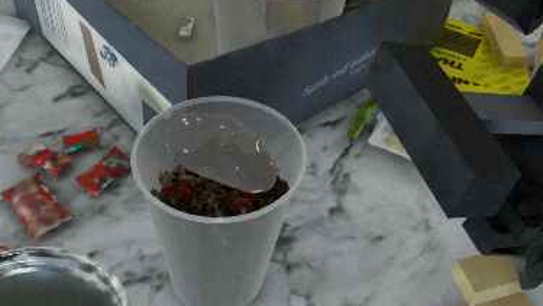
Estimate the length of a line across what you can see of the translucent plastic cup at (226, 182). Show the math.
True size ≈ 12.4 cm
Edge pixels: (197, 98), (262, 281)
Size in the image = sqrt((262 - 197)^2 + (281 - 98)^2) = 194 px
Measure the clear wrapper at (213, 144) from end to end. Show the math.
True size ≈ 6.8 cm
Edge pixels: (170, 127), (276, 170)
Size in the image = sqrt((276 - 170)^2 + (170 - 127)^2) = 114 px
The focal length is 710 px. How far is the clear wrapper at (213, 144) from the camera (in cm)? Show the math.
Depth = focal length * true size / size in the image = 710 * 6.8 / 114 = 42.4 cm
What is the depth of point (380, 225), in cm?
54.1
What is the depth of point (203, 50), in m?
0.66
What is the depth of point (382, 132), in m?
0.59
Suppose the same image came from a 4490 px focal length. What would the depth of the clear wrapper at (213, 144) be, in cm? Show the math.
Depth = focal length * true size / size in the image = 4490 * 6.8 / 114 = 267.8 cm
